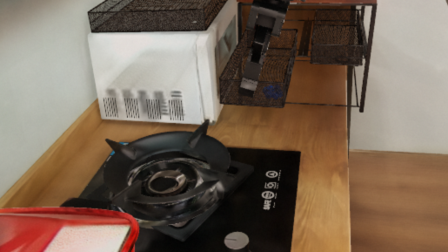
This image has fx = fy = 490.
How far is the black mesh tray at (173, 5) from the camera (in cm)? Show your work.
Actual span ≈ 31.2 cm
Endpoints: (94, 7), (224, 4)
Span in the image = √((224 - 94)² + (7 - 4)²) = 130 px
Distance from the camera = focal length · actual span / span in the image = 490 · 31.2 / 130 = 117.6 cm
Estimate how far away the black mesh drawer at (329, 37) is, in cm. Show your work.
Actual span ≈ 12.5 cm
Endpoints: (311, 37), (363, 37)
Span in the image = 363 - 311 = 52 px
Distance from the camera = focal length · actual span / span in the image = 490 · 12.5 / 52 = 117.8 cm
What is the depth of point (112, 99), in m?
1.161
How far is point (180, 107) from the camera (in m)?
1.119
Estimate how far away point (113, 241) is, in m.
0.535
